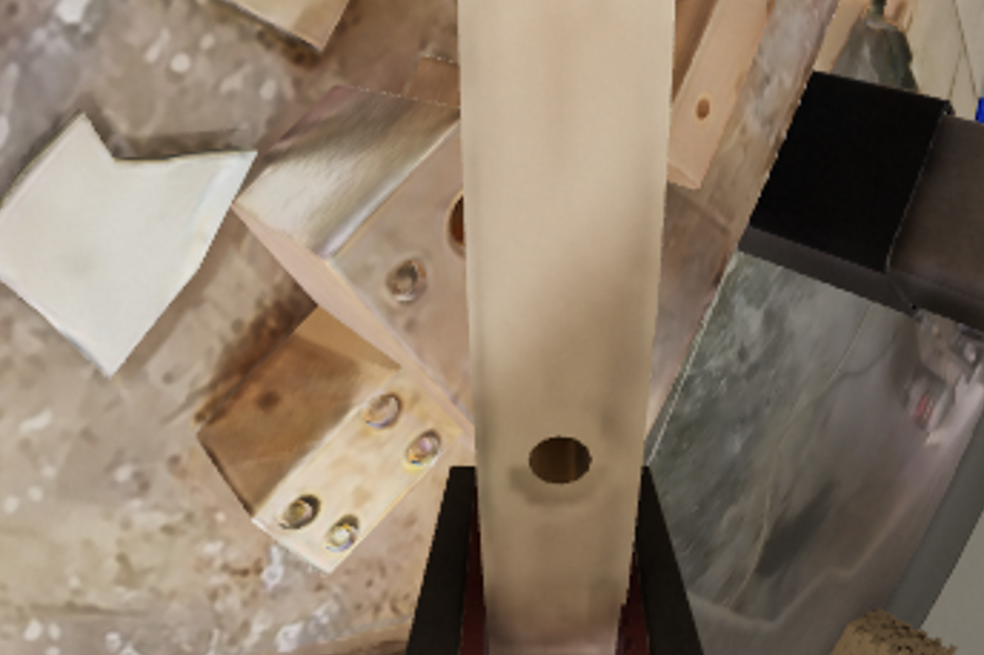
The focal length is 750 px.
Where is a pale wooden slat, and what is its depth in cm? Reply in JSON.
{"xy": [570, 290], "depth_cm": 7.8}
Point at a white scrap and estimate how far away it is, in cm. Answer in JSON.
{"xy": [95, 215], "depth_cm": 20.4}
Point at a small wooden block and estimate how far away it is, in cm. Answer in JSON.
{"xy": [324, 490], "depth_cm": 24.1}
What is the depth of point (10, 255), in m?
0.188
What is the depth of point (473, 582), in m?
0.103
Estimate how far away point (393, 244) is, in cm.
19.9
